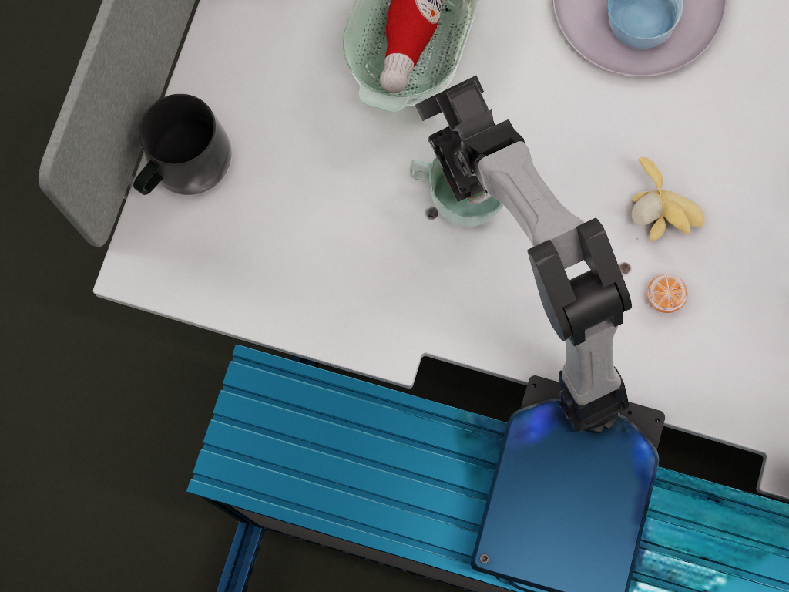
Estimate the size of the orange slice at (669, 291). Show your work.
Physical span ≈ 5.8 cm
Opposite edges: (649, 302), (685, 284)
Span in the image = √((685 − 649)² + (302 − 284)²) = 40 px
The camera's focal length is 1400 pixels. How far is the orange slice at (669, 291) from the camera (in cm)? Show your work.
Distance = focal length × physical span ÷ span in the image = 1400 × 5.8 ÷ 40 = 203.0 cm
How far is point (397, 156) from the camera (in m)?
2.151
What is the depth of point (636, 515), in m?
1.913
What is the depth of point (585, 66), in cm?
217.5
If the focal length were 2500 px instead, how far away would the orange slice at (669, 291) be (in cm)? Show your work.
Distance = focal length × physical span ÷ span in the image = 2500 × 5.8 ÷ 40 = 362.5 cm
